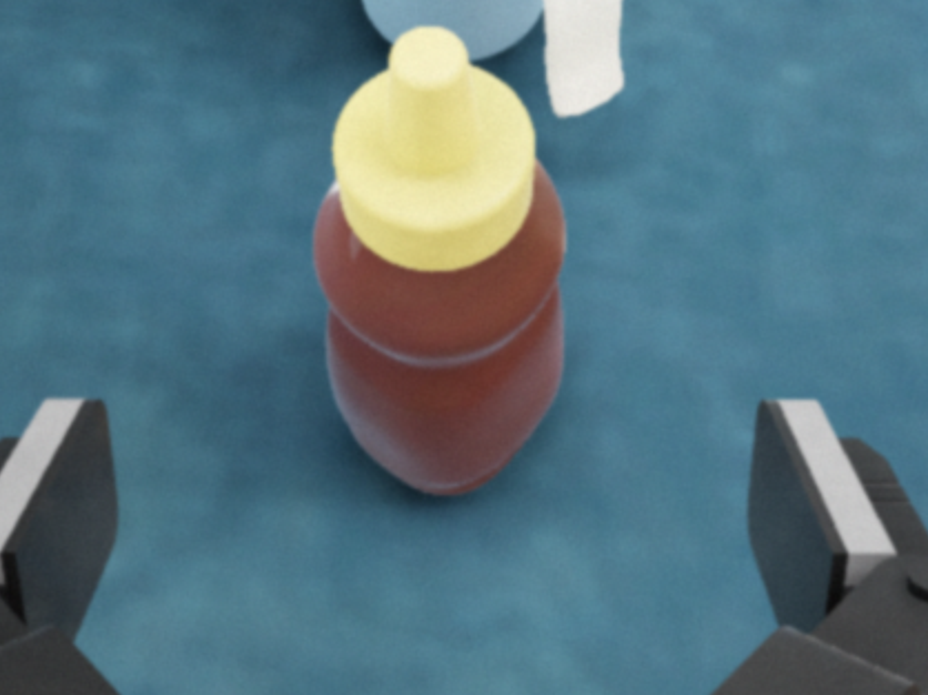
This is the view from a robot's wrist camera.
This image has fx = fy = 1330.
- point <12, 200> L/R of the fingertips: left
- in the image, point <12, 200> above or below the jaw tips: above
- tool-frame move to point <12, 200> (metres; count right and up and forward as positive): -0.135, -0.047, 0.228
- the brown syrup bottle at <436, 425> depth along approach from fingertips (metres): 0.115
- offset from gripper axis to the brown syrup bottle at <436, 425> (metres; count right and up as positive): -0.002, -0.062
